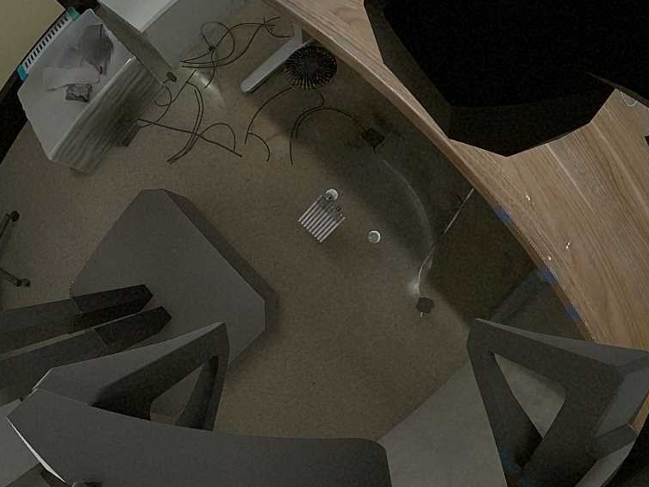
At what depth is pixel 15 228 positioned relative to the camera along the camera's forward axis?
1195mm

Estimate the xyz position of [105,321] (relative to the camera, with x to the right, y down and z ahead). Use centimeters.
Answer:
(-59.5, 21.1, 72.9)

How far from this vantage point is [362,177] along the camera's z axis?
1.195 m

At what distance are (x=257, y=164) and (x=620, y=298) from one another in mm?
1170

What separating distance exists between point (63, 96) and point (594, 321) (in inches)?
65.88

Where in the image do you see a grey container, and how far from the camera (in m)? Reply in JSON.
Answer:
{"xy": [71, 101], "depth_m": 0.908}

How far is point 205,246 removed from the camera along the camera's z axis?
93.4 cm

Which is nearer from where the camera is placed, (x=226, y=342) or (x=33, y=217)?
(x=226, y=342)

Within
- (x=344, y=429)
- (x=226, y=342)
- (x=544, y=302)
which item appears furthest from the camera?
(x=344, y=429)

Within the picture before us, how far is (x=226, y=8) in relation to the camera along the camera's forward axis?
3.757ft

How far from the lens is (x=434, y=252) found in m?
1.188

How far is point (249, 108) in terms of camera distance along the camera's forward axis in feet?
3.946

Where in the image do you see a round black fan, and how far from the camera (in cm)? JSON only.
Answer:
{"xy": [308, 78], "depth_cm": 114.9}

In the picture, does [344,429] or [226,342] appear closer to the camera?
[226,342]

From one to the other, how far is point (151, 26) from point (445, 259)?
1448 millimetres

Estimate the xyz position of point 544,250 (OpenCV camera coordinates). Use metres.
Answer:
(0.257, 0.008, 0.321)

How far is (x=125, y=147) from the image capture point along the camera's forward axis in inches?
47.29

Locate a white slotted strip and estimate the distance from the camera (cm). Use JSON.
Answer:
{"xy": [55, 33], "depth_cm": 91.6}

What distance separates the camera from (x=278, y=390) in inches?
46.36

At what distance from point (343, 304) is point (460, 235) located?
526 mm
